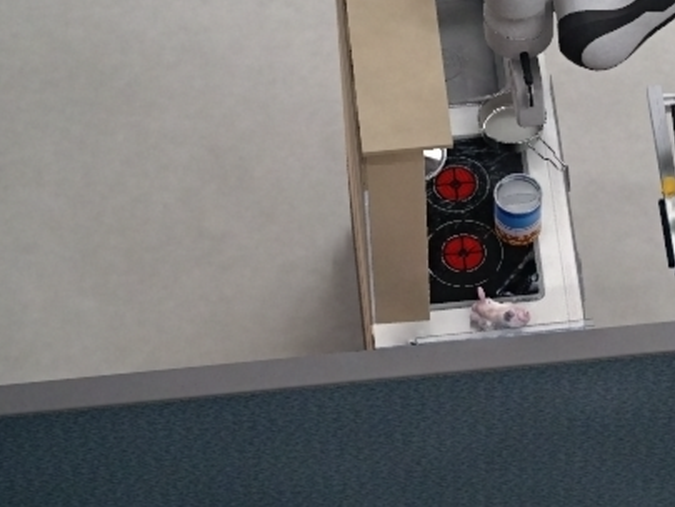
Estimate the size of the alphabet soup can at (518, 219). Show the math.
Actual size: about 9.9 cm
Edges: (518, 173), (518, 245)
Size in pixels = 245 - 173 = 72 px
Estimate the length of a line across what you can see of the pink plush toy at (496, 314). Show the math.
Actual size: about 7.5 cm
Edges: (473, 304), (522, 326)
Size in pixels = sqrt((522 - 473)^2 + (326 - 304)^2) = 54 px
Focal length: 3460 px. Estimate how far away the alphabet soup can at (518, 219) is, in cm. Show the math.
Depth = focal length * actual size / size in pixels = 3460 * 9.9 / 72 = 475.8 cm
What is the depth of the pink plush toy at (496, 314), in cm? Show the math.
Depth = focal length * actual size / size in pixels = 3460 * 7.5 / 54 = 480.6 cm
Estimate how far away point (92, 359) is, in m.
5.42
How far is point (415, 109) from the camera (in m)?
4.31
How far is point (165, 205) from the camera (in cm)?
557.7
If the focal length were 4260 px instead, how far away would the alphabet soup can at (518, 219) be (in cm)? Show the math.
Depth = focal length * actual size / size in pixels = 4260 * 9.9 / 72 = 585.8 cm
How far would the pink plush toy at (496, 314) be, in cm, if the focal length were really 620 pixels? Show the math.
Depth = focal length * actual size / size in pixels = 620 * 7.5 / 54 = 86.1 cm
